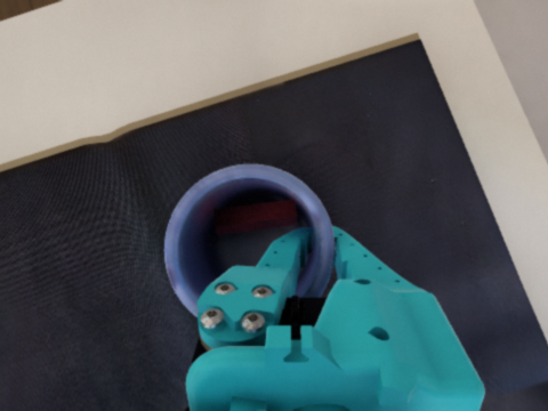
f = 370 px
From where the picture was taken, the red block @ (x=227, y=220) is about 19.5 centimetres away.
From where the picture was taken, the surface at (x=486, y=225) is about 22.1 centimetres away.
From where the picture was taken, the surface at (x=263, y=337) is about 8.5 centimetres away.
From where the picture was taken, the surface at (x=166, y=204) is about 23.2 centimetres away.
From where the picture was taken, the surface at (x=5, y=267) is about 23.4 centimetres away.
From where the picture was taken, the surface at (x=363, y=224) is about 22.5 centimetres away.
